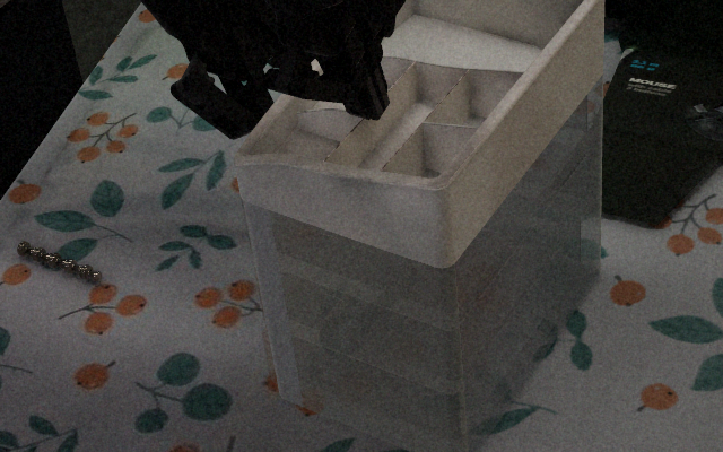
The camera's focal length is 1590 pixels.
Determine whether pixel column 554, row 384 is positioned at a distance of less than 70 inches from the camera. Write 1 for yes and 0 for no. 1
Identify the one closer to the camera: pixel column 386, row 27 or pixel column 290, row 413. Pixel column 386, row 27
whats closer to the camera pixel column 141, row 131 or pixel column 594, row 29 Pixel column 594, row 29
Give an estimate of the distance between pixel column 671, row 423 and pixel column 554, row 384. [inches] Roughly 3.4 inches
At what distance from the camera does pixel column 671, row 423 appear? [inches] Roughly 42.2 inches
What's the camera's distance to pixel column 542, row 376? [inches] Roughly 43.8 inches
